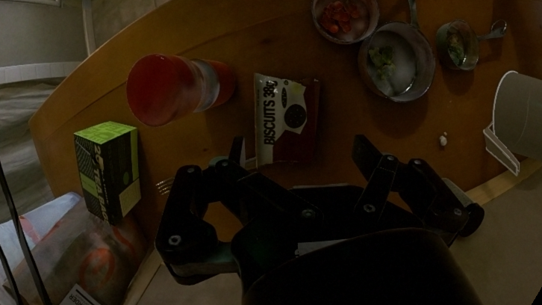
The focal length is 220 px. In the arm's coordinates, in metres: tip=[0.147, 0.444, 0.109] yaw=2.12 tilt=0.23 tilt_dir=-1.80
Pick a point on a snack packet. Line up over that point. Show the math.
Snack packet: at (289, 111)
Spot straight below the gripper: (298, 125)
Error right in the picture ≈ -0.010 m
Error up in the picture ≈ 0.014 m
Picture right, in the arm's axes = (cos(yaw), sin(yaw)) = (cos(2.12), sin(2.12)) = (-0.522, 0.853)
Picture up, in the arm's axes = (-sin(yaw), cos(yaw)) = (-0.853, -0.522)
Move = error right × picture right + error up × picture up = -0.010 × (-0.522, 0.853) + 0.014 × (-0.853, -0.522) = (-0.007, -0.016) m
Goal = tip + move = (0.147, 0.444) + (-0.007, -0.016) = (0.140, 0.428) m
Length of the move = √((-0.007)² + (-0.016)²) = 0.017 m
Lined up before moving (within 0.02 m)? 0.017 < 0.02, so yes
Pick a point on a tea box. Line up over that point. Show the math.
Tea box: at (112, 189)
Spot straight below the gripper: (298, 125)
Error right in the picture ≈ -0.226 m
Error up in the picture ≈ -0.076 m
Picture right, in the arm's axes = (cos(yaw), sin(yaw)) = (cos(2.12), sin(2.12)) = (-0.522, 0.853)
Picture up, in the arm's axes = (-sin(yaw), cos(yaw)) = (-0.853, -0.522)
Move = error right × picture right + error up × picture up = -0.226 × (-0.522, 0.853) + (-0.076) × (-0.853, -0.522) = (0.183, -0.153) m
Goal = tip + move = (0.147, 0.444) + (0.183, -0.153) = (0.330, 0.291) m
Length of the move = √(0.183² + (-0.153)²) = 0.239 m
Lined up before moving (within 0.02 m)? 0.239 ≥ 0.02, so no
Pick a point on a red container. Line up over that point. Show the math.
Red container: at (222, 90)
Spot straight below the gripper: (298, 125)
Error right in the picture ≈ -0.076 m
Error up in the picture ≈ 0.037 m
Picture right, in the arm's axes = (cos(yaw), sin(yaw)) = (cos(2.12), sin(2.12)) = (-0.522, 0.853)
Picture up, in the arm's axes = (-sin(yaw), cos(yaw)) = (-0.853, -0.522)
Move = error right × picture right + error up × picture up = -0.076 × (-0.522, 0.853) + 0.037 × (-0.853, -0.522) = (0.008, -0.084) m
Goal = tip + move = (0.147, 0.444) + (0.008, -0.084) = (0.155, 0.360) m
Length of the move = √(0.008² + (-0.084)²) = 0.084 m
Lined up before moving (within 0.02 m)? 0.084 ≥ 0.02, so no
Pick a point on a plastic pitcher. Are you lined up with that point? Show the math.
Plastic pitcher: at (505, 118)
Spot straight below the gripper: (298, 125)
Error right in the picture ≈ 0.319 m
Error up in the picture ≈ 0.024 m
Picture right, in the arm's axes = (cos(yaw), sin(yaw)) = (cos(2.12), sin(2.12)) = (-0.522, 0.853)
Picture up, in the arm's axes = (-sin(yaw), cos(yaw)) = (-0.853, -0.522)
Move = error right × picture right + error up × picture up = 0.319 × (-0.522, 0.853) + 0.024 × (-0.853, -0.522) = (-0.187, 0.260) m
Goal = tip + move = (0.147, 0.444) + (-0.187, 0.260) = (-0.040, 0.704) m
Length of the move = √((-0.187)² + 0.260²) = 0.320 m
Lined up (within 0.02 m)? 0.320 ≥ 0.02, so no
